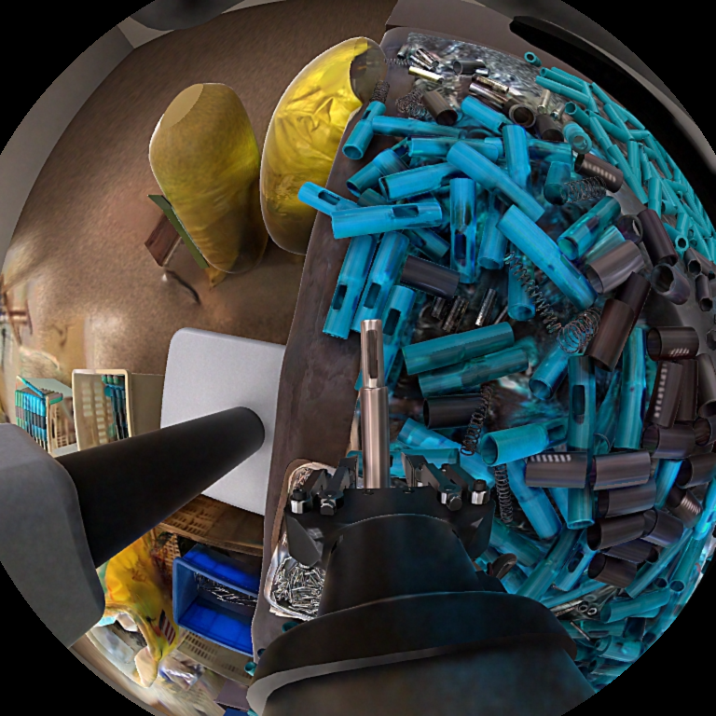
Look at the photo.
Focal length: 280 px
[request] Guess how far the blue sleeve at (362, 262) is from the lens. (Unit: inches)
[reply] 11.4
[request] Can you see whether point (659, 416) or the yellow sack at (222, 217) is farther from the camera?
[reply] yellow sack at (222, 217)
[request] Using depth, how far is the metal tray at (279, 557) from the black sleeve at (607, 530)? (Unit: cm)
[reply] 36.1
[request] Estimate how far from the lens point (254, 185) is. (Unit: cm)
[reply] 66.8
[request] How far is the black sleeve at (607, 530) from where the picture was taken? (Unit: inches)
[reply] 6.1
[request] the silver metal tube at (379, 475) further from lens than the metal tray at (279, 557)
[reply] nope
